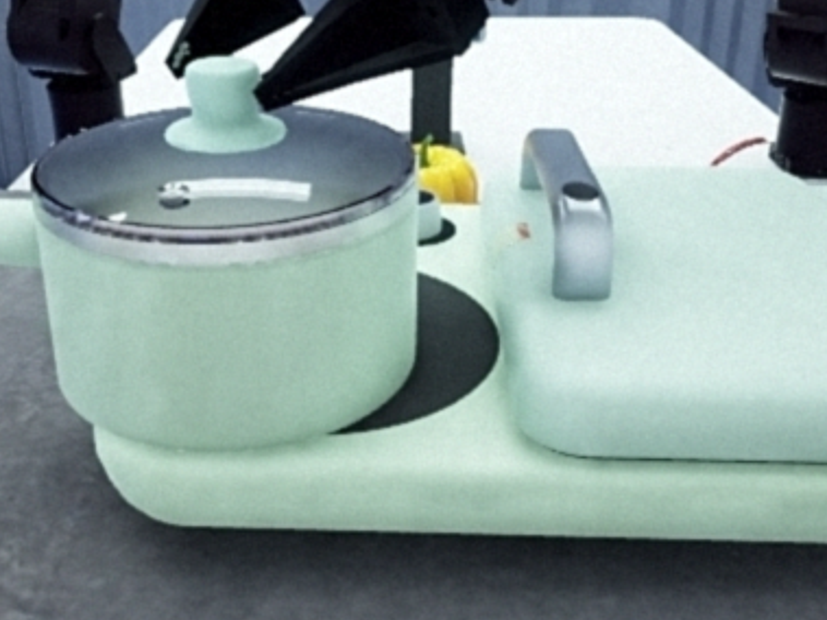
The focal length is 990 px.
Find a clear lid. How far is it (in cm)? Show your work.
Pixel: (149, 160)
Edge pixels: (48, 149), (414, 149)
Apparent size = 414 - 48 = 366 px
Actual size ≈ 15.4 cm
Distance from the camera = focal length * actual size / apparent size = 990 * 15.4 / 366 = 41.7 cm
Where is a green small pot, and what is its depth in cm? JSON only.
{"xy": [169, 383], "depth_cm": 36.5}
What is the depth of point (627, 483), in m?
0.364
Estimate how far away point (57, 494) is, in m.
0.439
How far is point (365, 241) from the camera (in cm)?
36.7
